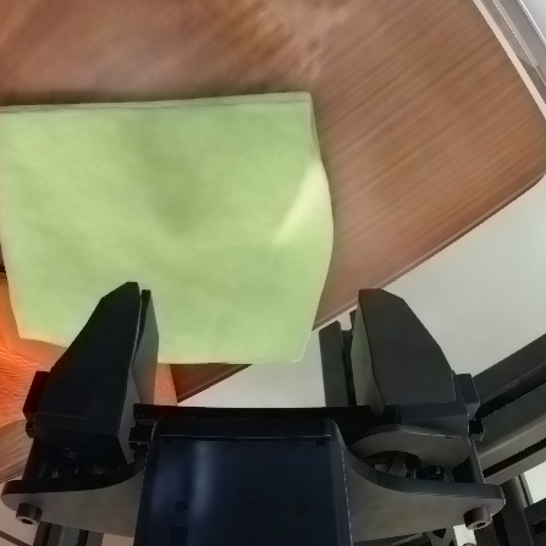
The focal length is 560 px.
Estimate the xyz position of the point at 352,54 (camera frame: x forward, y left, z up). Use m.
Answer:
(0.146, -0.022, 0.060)

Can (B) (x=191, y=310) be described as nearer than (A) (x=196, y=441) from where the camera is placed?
No

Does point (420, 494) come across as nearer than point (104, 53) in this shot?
Yes

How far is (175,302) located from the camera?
0.190 meters

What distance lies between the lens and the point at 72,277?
182mm

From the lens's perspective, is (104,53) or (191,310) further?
(191,310)

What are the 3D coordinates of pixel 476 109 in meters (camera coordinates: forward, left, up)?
(0.157, -0.062, 0.047)

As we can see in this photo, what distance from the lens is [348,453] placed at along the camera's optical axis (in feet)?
0.289

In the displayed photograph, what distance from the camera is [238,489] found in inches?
2.92

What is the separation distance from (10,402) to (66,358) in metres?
0.140

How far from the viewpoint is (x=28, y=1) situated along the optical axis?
13.3cm

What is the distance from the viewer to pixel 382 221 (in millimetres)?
182

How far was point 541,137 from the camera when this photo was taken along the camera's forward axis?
163 millimetres

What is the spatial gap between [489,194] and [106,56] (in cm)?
12.9

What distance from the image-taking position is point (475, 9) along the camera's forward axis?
137 mm

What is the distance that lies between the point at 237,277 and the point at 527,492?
1.055 feet

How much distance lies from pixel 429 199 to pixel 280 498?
127 mm

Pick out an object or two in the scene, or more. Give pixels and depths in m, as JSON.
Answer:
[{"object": "green cloth", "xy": [209, 165], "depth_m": 0.162}]
